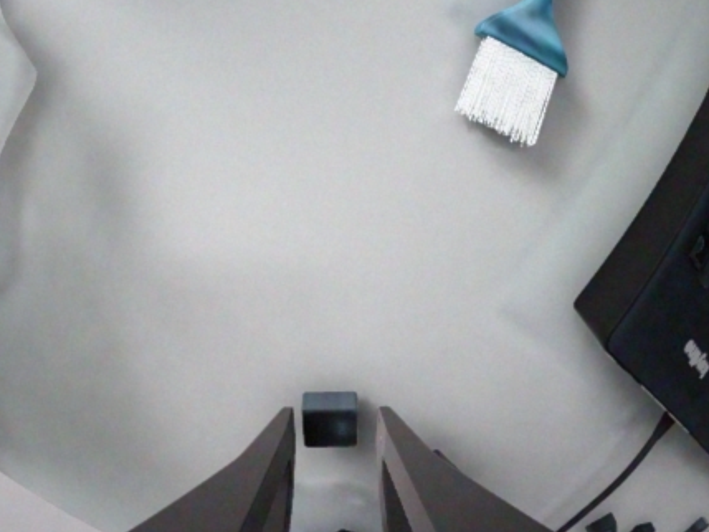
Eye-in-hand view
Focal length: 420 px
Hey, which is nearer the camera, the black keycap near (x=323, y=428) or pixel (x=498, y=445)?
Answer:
the black keycap near (x=323, y=428)
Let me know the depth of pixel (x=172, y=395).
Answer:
roughly 11.6cm
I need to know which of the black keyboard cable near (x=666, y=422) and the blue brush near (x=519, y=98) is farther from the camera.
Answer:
the black keyboard cable
